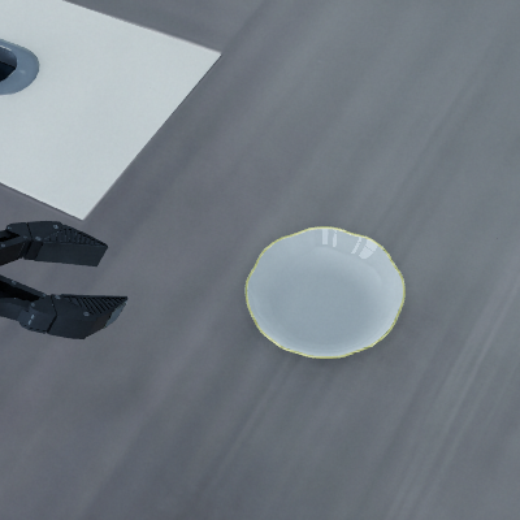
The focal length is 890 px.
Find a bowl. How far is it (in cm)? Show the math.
Location: (343, 300)
Opposite edges: (251, 271), (399, 315)
Span in pixels = √((399 - 251)² + (315 - 271)²) = 154 px
Physical span ≈ 15.4 cm
Distance = focal length · physical span / span in pixels = 890 · 15.4 / 154 = 89.0 cm
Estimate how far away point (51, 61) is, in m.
1.17
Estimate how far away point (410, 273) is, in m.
0.92
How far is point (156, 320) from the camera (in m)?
0.92
